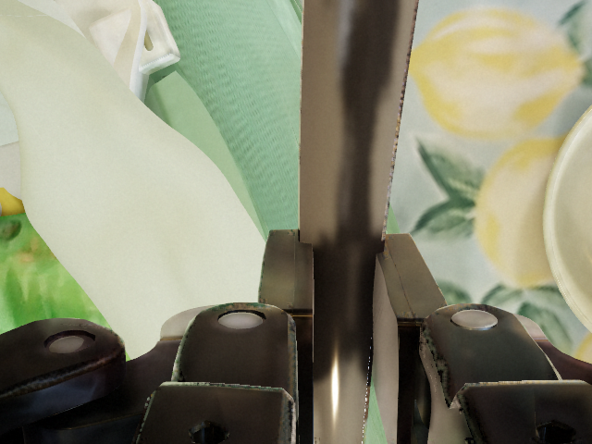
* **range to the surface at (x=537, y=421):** 6.2 cm
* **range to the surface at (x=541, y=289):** 43.5 cm
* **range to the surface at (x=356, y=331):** 12.3 cm
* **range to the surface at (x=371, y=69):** 11.7 cm
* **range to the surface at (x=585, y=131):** 39.7 cm
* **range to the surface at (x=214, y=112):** 24.1 cm
